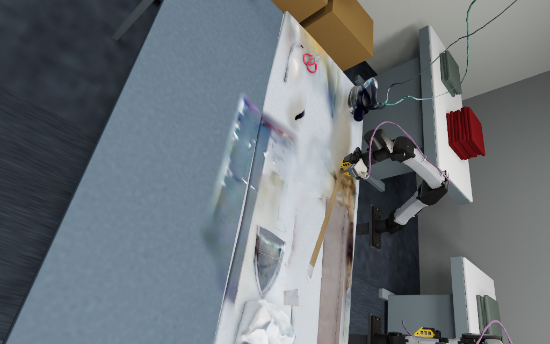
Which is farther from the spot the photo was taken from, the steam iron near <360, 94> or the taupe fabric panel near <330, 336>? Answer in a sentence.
Depth comparison of the steam iron near <360, 94> and the taupe fabric panel near <330, 336>: the farther is the steam iron.

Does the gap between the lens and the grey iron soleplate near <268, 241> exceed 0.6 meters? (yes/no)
yes

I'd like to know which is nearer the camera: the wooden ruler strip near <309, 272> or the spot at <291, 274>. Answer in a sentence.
Of the wooden ruler strip near <309, 272> and the spot at <291, 274>, nearest the camera position is the wooden ruler strip near <309, 272>.

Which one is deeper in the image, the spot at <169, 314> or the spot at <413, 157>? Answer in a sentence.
Of the spot at <413, 157> and the spot at <169, 314>, the one sitting further away is the spot at <413, 157>.

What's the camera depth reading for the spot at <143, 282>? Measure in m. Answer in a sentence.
Relative to the camera, the spot at <143, 282> sits at a depth of 0.91 meters.

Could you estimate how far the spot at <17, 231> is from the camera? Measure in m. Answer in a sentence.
The depth of the spot at <17, 231> is 1.39 meters.

